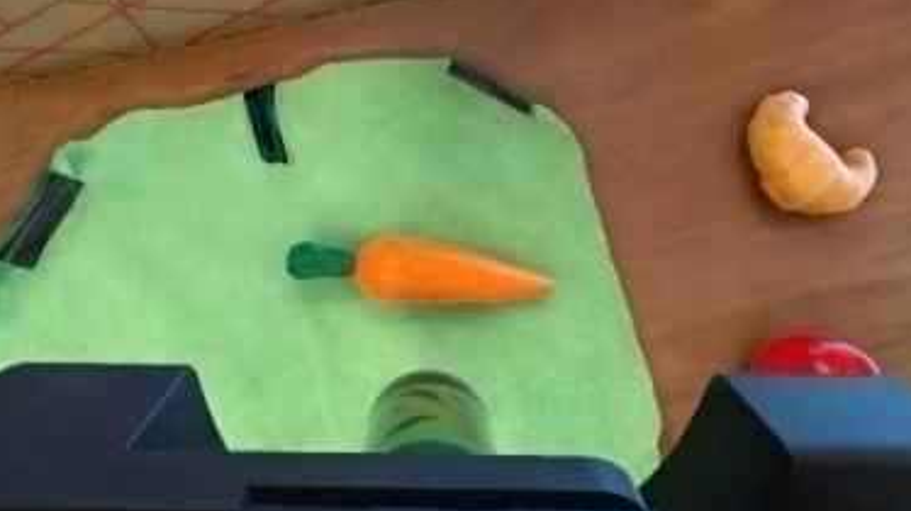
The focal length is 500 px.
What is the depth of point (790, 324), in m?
0.24
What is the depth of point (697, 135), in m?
0.25
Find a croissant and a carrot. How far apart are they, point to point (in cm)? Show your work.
Croissant: pixel (814, 171), depth ~ 22.1 cm
Carrot: pixel (388, 271), depth ~ 20.9 cm
Difference in the image plane ~ 19.4 cm
Depth difference = 22.1 - 20.9 = 1.2 cm
Distance = sqrt(difference in the image plane**2 + depth difference**2) = sqrt(19.4**2 + 1.2**2) = 19.4 cm
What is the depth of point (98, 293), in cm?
23.6
